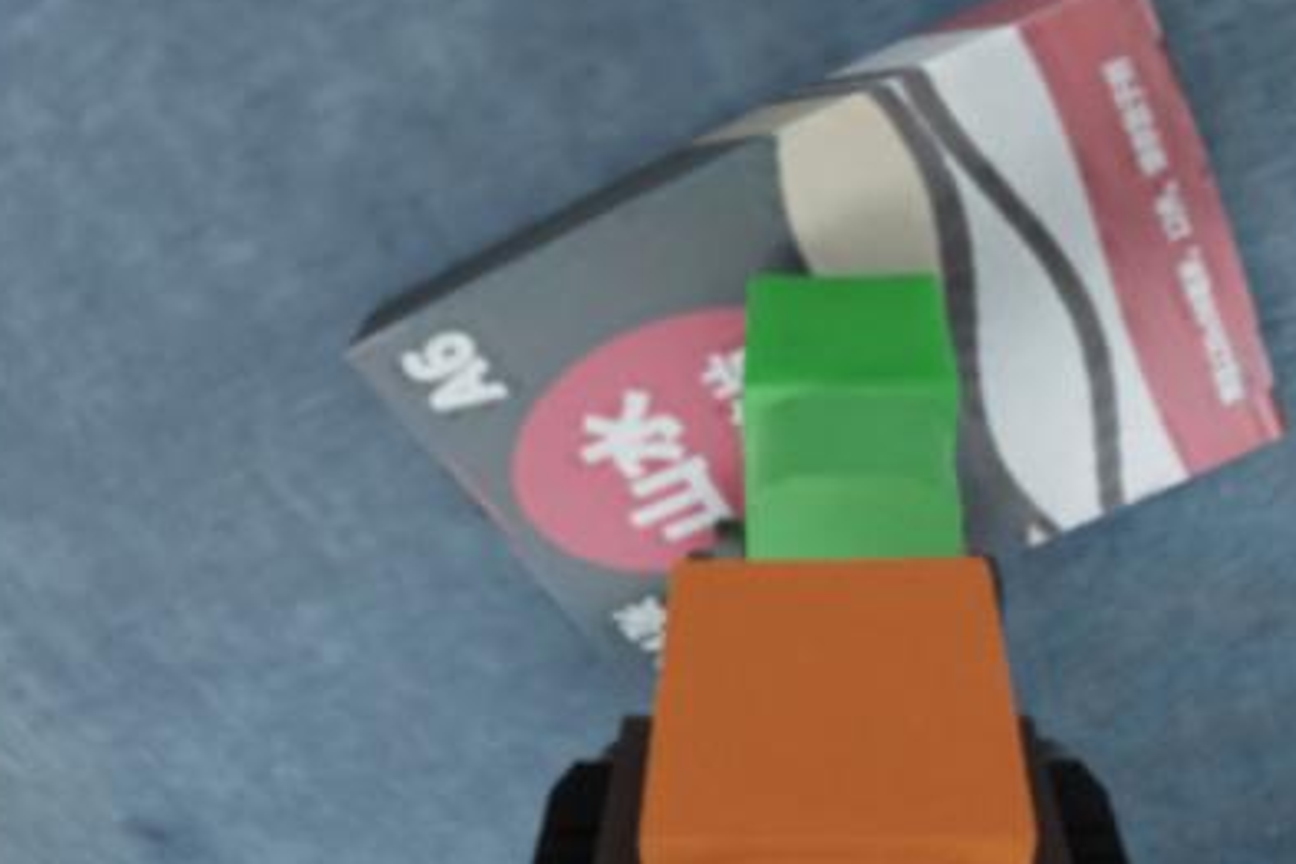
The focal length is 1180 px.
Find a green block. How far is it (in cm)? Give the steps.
Location: (872, 413)
Edge pixels: (742, 420), (956, 415)
Size in pixels = √((956 - 742)² + (420 - 415)²) = 214 px
True size ≈ 3.1 cm
Distance from the camera = focal length × true size / size in pixels = 1180 × 3.1 / 214 = 17.1 cm
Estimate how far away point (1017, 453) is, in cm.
22.1
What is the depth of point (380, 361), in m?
0.211
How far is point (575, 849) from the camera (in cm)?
10.9
